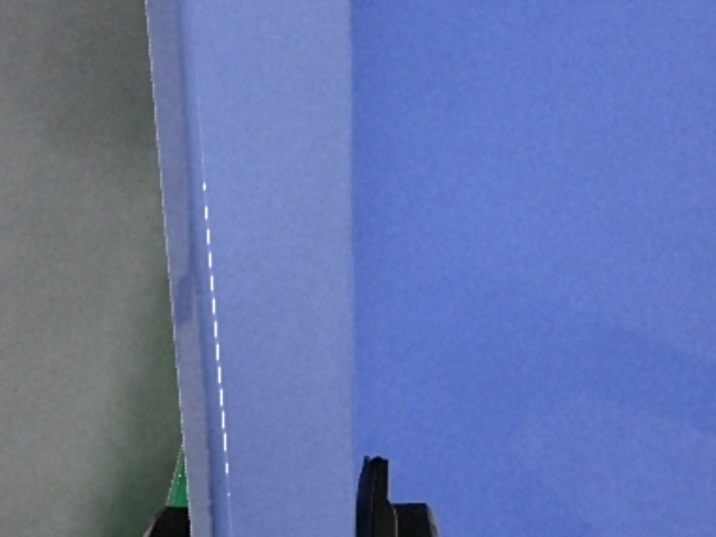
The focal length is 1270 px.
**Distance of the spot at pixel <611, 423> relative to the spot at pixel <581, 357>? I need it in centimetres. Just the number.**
1.7

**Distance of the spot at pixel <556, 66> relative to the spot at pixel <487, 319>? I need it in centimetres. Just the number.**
3.0

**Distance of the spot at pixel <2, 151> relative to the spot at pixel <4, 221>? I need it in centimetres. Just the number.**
1.4

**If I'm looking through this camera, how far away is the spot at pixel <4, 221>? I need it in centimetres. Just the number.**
24.6

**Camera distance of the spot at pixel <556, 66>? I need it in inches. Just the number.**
5.5

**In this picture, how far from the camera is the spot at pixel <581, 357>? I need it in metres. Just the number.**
0.166

